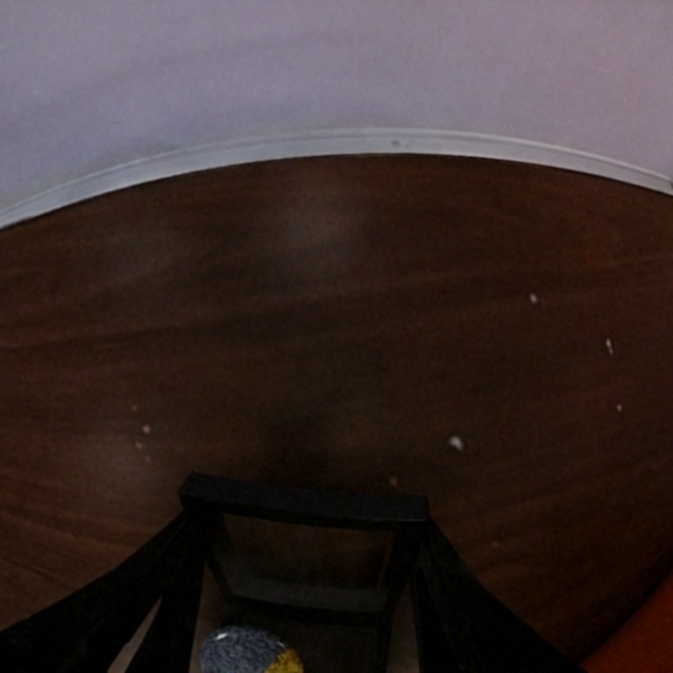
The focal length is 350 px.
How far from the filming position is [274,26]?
0.127 meters

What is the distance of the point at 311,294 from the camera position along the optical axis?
0.155 meters

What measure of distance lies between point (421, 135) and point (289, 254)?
0.458 ft

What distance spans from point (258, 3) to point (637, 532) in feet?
1.158

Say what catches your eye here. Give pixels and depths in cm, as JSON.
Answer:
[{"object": "small black display box", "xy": [336, 612], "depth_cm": 10.3}]

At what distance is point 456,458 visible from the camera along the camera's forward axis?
0.137 metres

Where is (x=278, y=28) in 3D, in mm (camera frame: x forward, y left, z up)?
(128, 30, 161)

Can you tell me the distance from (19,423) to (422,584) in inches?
8.13

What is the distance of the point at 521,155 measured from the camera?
0.691 feet

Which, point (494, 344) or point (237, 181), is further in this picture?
point (237, 181)

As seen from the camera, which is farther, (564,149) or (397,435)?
(564,149)

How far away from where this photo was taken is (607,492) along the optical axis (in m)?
0.132

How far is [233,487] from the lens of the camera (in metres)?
0.085

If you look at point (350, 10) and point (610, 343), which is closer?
point (350, 10)

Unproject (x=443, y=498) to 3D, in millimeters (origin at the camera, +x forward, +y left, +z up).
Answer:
(132, -46, -69)

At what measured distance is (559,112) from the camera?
184 millimetres

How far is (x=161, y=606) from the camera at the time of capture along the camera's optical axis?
0.070 m

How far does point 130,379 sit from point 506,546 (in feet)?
0.628
